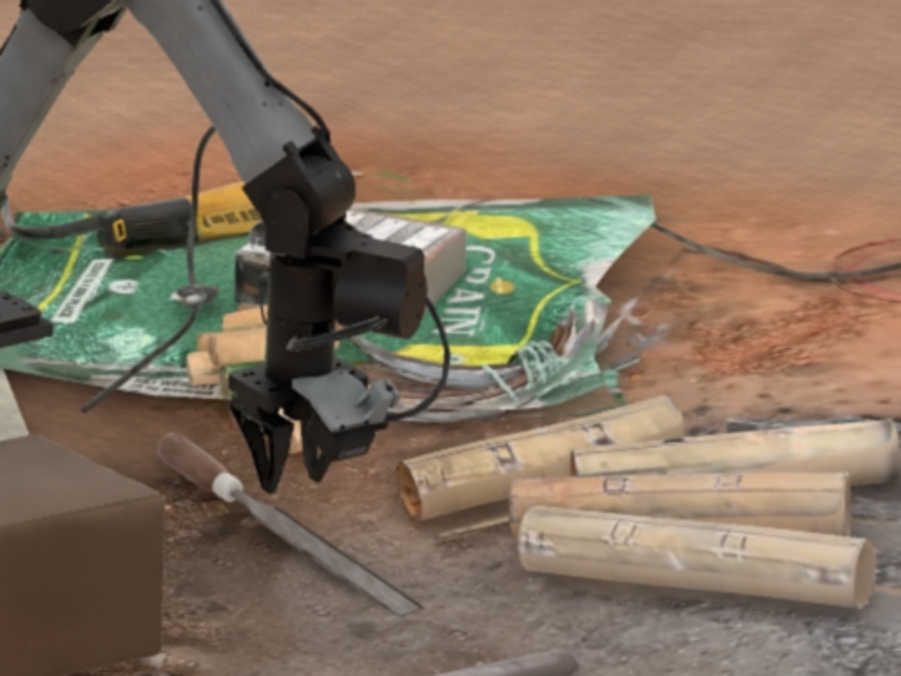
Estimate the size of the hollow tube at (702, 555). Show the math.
Actual size ≈ 28.2 cm
Opposite edges: (518, 534), (875, 575)
Size in the image = sqrt((875 - 518)^2 + (575 - 534)^2) = 359 px
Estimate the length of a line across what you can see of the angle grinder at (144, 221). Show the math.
Actual size ≈ 5.1 cm
Opposite edges: (142, 205), (150, 250)
Size in the image = sqrt((150 - 142)^2 + (250 - 205)^2) = 46 px
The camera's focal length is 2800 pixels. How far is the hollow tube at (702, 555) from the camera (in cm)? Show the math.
Depth = focal length * actual size / size in the image = 2800 * 28.2 / 359 = 219.9 cm
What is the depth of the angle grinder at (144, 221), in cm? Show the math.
Depth = focal length * actual size / size in the image = 2800 * 5.1 / 46 = 310.4 cm
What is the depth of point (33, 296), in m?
2.856
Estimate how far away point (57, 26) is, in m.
2.250
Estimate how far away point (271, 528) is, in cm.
237.0
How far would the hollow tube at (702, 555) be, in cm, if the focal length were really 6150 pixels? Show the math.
Depth = focal length * actual size / size in the image = 6150 * 28.2 / 359 = 483.1 cm
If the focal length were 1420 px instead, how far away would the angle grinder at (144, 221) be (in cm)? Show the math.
Depth = focal length * actual size / size in the image = 1420 * 5.1 / 46 = 157.4 cm
